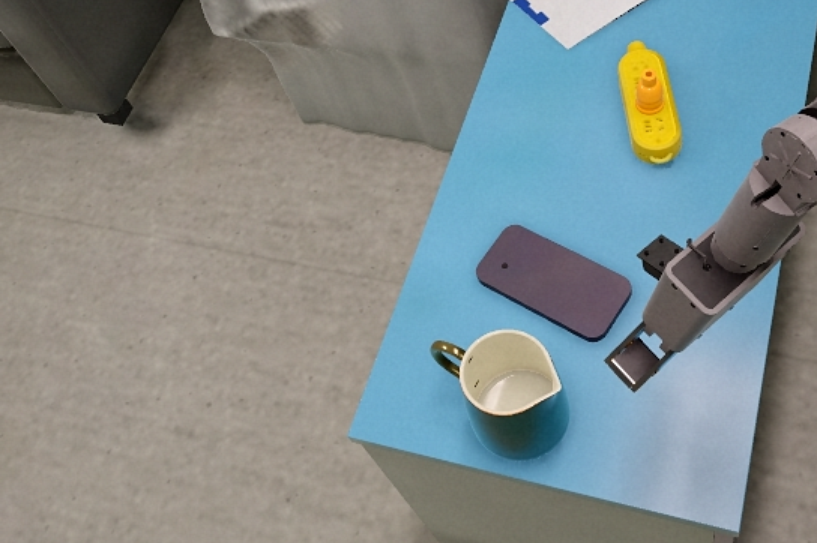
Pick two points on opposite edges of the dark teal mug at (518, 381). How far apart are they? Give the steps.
True size ~ 9.6 cm
Endpoints: (467, 410), (554, 362)
Apparent size = sqrt((554 - 467)**2 + (410 - 362)**2) = 99 px
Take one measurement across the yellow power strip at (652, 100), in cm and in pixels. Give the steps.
True size ~ 5.9 cm
Endpoints: (623, 107), (672, 97)
Apparent size = sqrt((672 - 623)**2 + (107 - 97)**2) = 50 px
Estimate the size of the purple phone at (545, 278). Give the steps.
True size ~ 16.6 cm
Endpoints: (488, 250), (618, 315)
Apparent size = sqrt((618 - 488)**2 + (315 - 250)**2) = 145 px
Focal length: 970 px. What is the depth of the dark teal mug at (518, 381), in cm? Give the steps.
Depth = focal length * true size / apparent size = 970 * 9.6 / 99 = 94.1 cm
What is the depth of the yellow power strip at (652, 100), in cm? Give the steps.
Depth = focal length * true size / apparent size = 970 * 5.9 / 50 = 114.5 cm
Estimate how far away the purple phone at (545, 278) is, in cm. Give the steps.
Depth = focal length * true size / apparent size = 970 * 16.6 / 145 = 111.0 cm
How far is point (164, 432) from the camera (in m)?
2.004
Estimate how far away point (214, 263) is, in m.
2.219
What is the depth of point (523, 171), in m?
1.166
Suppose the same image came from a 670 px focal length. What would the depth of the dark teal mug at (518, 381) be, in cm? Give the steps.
Depth = focal length * true size / apparent size = 670 * 9.6 / 99 = 65.0 cm
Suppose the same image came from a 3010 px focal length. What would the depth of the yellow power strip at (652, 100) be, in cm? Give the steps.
Depth = focal length * true size / apparent size = 3010 * 5.9 / 50 = 355.2 cm
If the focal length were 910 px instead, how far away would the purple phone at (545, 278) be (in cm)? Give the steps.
Depth = focal length * true size / apparent size = 910 * 16.6 / 145 = 104.2 cm
